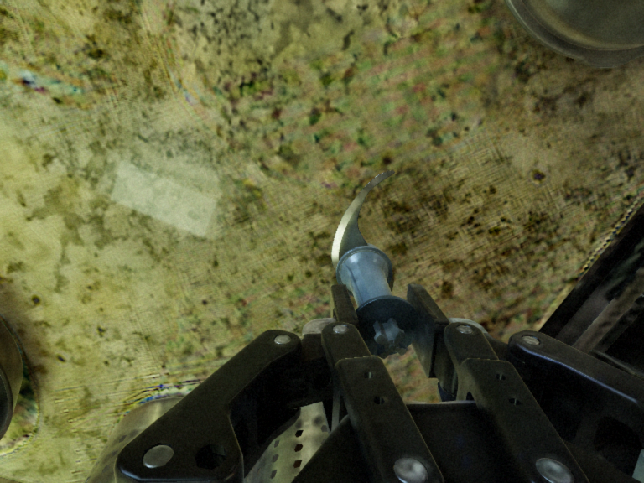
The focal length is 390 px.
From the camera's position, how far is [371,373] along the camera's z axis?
3.65 inches

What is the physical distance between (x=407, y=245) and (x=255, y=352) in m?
0.171

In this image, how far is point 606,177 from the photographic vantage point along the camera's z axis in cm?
24.3

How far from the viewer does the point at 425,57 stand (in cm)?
21.5

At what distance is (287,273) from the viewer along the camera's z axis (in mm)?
265

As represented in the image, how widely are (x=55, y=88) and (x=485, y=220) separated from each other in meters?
0.269

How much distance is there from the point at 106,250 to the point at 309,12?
7.59 inches

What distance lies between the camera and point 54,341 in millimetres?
283

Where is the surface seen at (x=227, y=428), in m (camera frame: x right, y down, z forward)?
(-0.020, 0.039, 0.080)

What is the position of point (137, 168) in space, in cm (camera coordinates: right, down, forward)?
(-11.2, -4.5, 23.5)

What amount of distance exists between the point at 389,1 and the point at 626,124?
159mm

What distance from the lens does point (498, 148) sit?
0.771ft

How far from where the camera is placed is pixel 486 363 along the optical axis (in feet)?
0.323

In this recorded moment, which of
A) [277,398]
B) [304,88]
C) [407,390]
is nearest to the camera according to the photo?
[277,398]

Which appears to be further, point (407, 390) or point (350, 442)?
point (407, 390)

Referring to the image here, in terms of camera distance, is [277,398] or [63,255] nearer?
[277,398]

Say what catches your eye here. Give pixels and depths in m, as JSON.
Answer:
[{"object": "food processor blade", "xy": [365, 264], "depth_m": 0.184}]

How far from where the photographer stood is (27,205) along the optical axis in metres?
0.243
